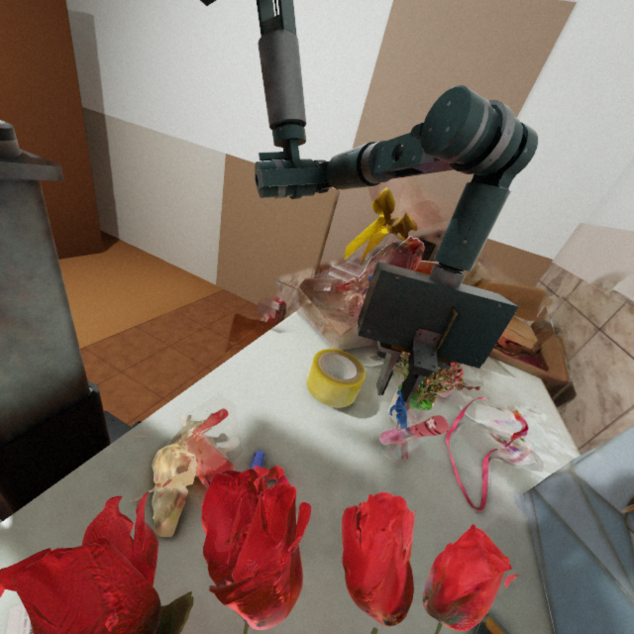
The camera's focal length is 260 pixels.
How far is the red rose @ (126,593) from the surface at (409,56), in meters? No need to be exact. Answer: 2.0
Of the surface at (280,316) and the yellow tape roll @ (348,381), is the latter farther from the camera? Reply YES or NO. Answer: NO.
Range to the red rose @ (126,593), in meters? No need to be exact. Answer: 0.1
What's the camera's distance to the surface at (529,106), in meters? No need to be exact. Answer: 1.3
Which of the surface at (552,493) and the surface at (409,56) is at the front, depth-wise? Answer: surface at (552,493)
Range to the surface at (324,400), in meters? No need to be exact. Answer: 0.5
